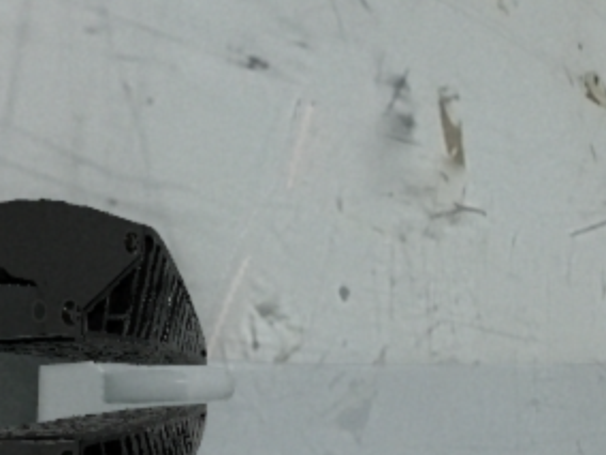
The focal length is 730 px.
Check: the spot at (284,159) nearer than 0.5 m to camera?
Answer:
Yes.
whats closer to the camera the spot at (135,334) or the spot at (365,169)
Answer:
The spot at (135,334).
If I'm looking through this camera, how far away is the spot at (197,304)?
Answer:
Approx. 0.219 m.
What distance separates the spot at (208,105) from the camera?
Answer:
Approx. 0.232 m.
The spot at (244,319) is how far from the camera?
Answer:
Approx. 0.226 m.
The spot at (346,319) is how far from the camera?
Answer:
Approx. 0.245 m.
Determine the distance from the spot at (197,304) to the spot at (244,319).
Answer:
Approx. 0.015 m.
